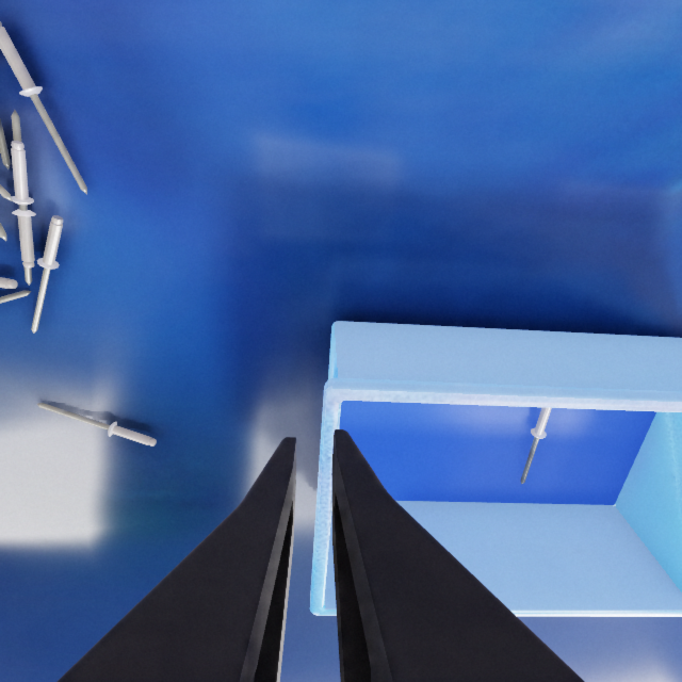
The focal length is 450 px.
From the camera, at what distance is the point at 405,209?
149 millimetres

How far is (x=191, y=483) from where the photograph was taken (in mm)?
196

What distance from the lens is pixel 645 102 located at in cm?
13.8

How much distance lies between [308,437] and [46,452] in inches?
4.25

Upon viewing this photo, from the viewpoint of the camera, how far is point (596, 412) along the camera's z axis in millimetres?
186

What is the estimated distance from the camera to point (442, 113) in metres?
0.137

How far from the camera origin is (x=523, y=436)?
190 millimetres

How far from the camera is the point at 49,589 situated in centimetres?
22.2

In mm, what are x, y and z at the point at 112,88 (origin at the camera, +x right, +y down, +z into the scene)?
(-66, -73, 130)

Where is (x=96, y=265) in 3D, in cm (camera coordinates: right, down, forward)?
(-8.3, -2.5, 15.2)

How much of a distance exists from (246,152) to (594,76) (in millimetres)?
107

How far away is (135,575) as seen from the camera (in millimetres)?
220

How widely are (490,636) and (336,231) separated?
12.5 cm

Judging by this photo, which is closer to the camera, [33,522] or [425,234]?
[425,234]

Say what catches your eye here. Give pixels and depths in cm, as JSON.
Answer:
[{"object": "white rivet", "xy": [20, 187], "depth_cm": 13.6}]

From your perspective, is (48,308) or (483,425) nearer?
(48,308)

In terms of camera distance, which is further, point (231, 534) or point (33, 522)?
point (33, 522)

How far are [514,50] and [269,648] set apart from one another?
6.41 inches
